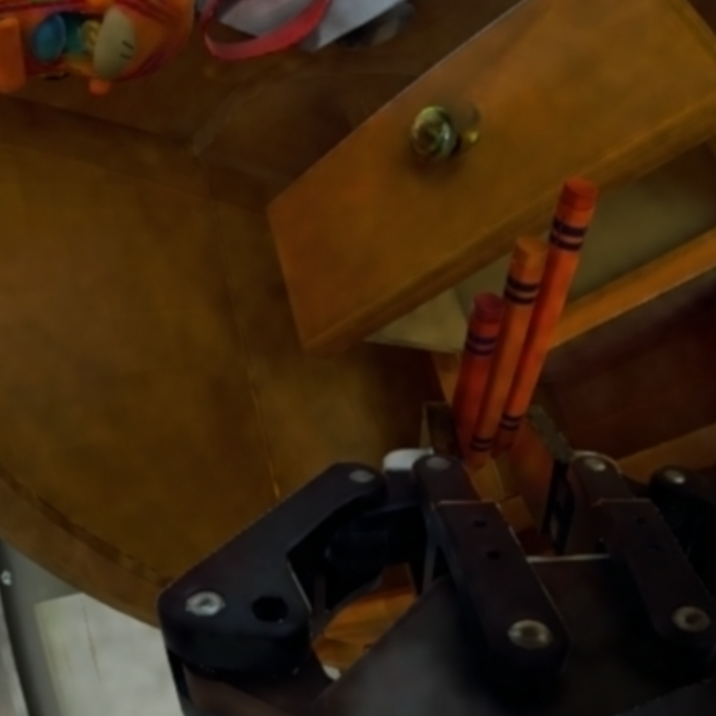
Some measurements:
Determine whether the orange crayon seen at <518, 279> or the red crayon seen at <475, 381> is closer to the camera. the orange crayon
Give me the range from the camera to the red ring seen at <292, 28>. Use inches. approx. 13.0 in
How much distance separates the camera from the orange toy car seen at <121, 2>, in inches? approx. 9.7 in
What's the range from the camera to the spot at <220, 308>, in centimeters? approx. 39.3 cm
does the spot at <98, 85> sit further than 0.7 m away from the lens no
